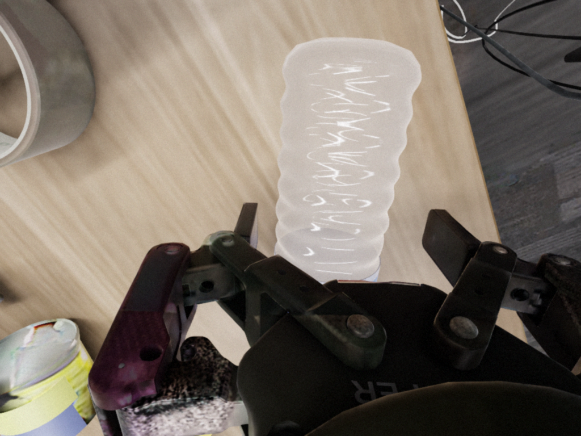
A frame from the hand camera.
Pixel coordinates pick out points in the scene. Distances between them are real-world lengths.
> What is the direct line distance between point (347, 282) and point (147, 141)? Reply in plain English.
Just about 6.0 inches.
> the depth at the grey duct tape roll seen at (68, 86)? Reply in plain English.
Roughly 6.1 inches.
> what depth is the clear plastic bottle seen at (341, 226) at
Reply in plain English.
5.8 inches or so.
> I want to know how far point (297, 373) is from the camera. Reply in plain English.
Roughly 2.7 inches from the viewpoint.
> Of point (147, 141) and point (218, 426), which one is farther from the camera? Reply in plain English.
My answer is point (147, 141).
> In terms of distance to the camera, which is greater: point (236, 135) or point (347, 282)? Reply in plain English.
Point (236, 135), I'd say.
